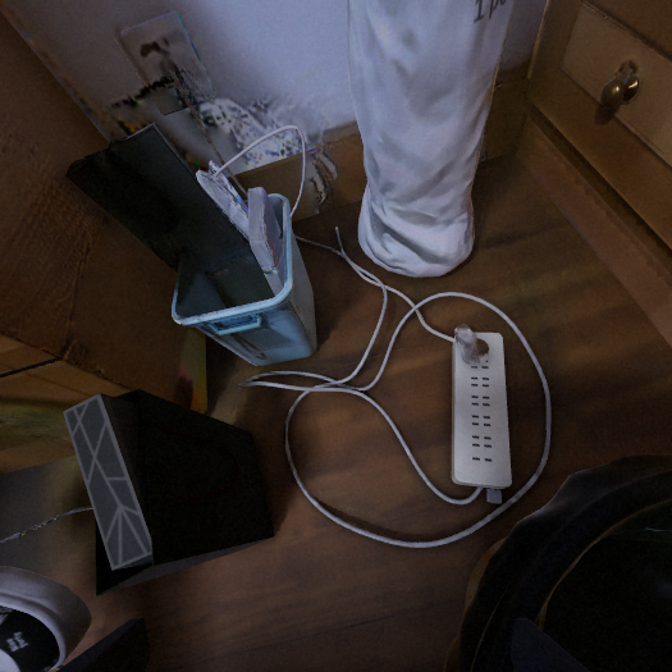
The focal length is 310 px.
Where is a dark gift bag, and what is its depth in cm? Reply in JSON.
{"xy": [206, 480], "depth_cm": 32.4}
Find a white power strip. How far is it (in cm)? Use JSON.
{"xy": [478, 401], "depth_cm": 41.0}
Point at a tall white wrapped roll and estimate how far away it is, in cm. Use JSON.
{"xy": [420, 176], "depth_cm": 37.4}
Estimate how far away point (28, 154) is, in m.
0.320
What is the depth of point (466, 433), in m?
0.396
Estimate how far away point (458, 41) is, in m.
0.262
